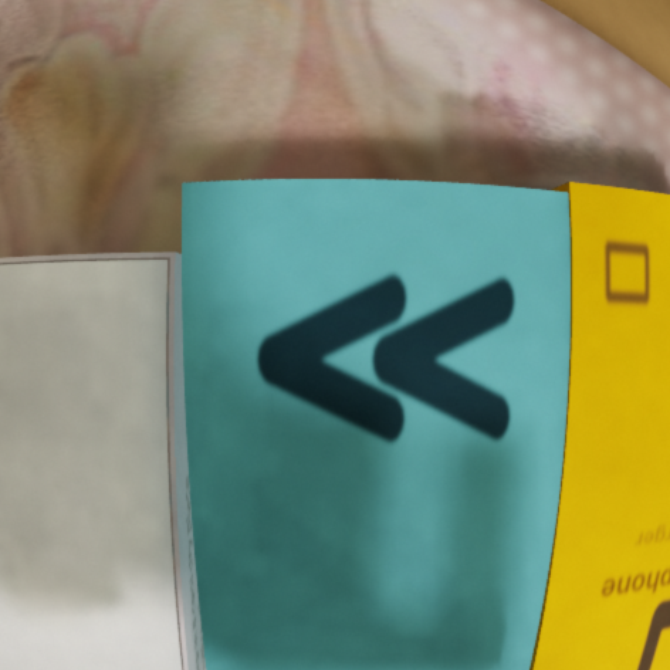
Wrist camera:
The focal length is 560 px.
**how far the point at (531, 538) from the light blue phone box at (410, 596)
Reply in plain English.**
It's about 3.4cm.

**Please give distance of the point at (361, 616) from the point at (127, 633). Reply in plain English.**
approx 7.5cm

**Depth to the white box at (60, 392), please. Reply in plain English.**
About 13.8cm.

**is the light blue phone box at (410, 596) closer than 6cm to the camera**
nope

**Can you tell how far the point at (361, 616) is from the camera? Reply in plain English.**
I'd say 12.7cm.

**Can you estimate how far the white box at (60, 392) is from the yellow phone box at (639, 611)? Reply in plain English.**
Looks like 17.5cm.

